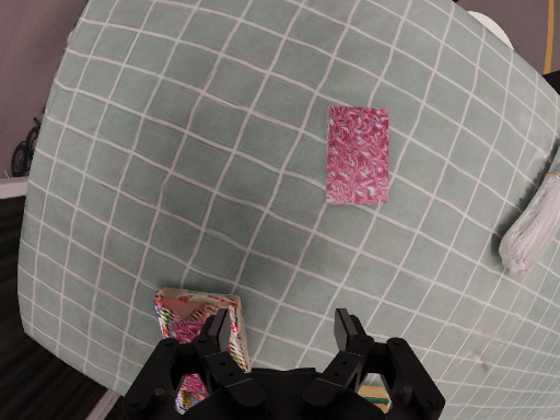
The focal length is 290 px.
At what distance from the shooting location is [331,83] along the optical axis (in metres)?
0.23

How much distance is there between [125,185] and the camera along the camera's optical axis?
248mm

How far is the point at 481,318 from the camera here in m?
0.27

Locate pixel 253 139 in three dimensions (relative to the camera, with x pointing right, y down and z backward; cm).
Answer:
(-2.3, -6.1, -24.4)

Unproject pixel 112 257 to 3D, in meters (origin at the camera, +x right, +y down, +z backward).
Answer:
(-0.172, 0.049, -0.259)

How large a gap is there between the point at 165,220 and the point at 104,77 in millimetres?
158

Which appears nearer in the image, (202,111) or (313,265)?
(202,111)

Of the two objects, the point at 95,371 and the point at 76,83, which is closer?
the point at 76,83

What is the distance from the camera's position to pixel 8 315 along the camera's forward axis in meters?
0.27

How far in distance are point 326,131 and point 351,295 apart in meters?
0.15

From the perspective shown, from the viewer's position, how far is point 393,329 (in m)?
0.27

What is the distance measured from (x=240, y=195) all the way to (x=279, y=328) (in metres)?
0.14

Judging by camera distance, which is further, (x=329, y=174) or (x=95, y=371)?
(x=95, y=371)

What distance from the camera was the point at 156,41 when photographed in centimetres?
22.3

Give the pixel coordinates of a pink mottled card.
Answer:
(346, 154)

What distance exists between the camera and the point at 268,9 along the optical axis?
22.0 cm

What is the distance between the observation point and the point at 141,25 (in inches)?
8.66

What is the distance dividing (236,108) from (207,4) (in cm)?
11.1
